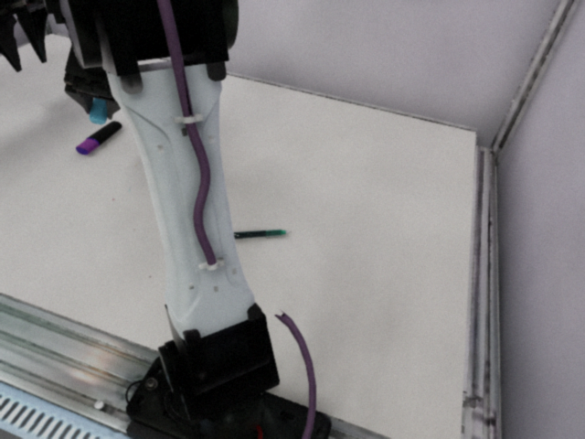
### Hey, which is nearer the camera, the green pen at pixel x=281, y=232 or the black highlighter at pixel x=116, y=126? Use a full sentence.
Of the green pen at pixel x=281, y=232 and the black highlighter at pixel x=116, y=126, the shallower in depth is the green pen.

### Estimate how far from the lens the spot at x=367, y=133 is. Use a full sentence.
The distance between the lens and the spot at x=367, y=133 is 899 mm.

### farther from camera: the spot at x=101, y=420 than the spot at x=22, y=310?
no

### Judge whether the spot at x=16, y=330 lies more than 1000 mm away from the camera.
no

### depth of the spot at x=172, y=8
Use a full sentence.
The z-distance from the camera to the spot at x=172, y=8 is 238 mm.

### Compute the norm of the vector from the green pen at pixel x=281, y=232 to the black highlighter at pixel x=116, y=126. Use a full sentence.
The green pen at pixel x=281, y=232 and the black highlighter at pixel x=116, y=126 are 410 mm apart.

